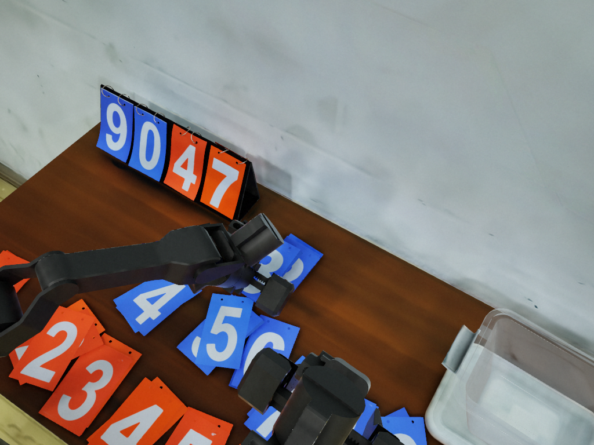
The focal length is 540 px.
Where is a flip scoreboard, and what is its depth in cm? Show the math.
Pixel: (236, 187)
Opposite edges: (100, 112), (257, 200)
Span in the image = √((257 - 100)² + (200 - 112)²) = 180 px
True span ≈ 37.1 cm
Distance from the camera = focal length × true span / span in the image = 540 × 37.1 / 180 = 111.3 cm
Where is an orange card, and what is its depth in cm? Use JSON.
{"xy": [100, 371], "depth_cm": 90.1}
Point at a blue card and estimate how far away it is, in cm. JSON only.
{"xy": [186, 346], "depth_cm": 93.8}
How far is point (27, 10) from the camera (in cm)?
123.1
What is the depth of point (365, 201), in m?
1.068
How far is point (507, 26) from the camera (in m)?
0.686
